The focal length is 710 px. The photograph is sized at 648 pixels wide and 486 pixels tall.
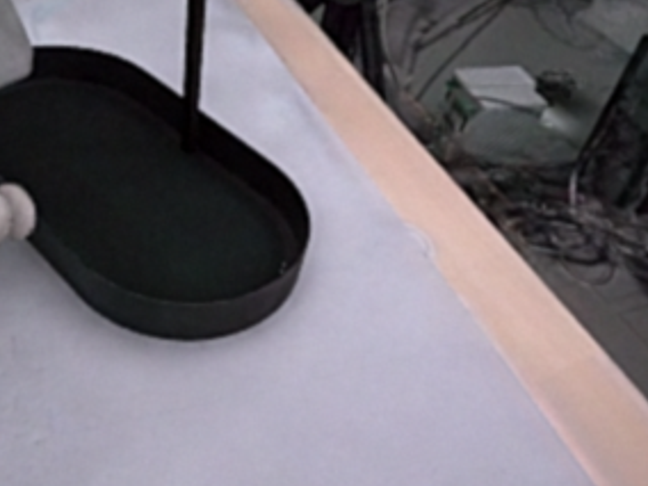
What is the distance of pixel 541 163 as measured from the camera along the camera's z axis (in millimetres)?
1822

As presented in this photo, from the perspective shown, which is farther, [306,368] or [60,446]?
[306,368]

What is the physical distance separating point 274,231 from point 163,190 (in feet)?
0.27

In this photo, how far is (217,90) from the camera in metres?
0.58

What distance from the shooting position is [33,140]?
18.86 inches

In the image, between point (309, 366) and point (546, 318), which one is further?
point (546, 318)

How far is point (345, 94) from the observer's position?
65.9cm

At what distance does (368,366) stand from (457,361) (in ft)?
0.17

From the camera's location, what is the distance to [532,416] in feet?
1.34

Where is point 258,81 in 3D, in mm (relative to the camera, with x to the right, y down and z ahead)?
(-57, -140, 607)

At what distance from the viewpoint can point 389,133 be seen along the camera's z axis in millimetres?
625

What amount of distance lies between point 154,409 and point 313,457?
0.08m

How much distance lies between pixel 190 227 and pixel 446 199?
215mm

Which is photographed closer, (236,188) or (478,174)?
(236,188)

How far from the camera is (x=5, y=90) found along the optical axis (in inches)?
20.34

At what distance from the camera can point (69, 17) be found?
628mm

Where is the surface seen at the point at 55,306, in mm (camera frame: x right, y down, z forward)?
(-151, 37, 382)
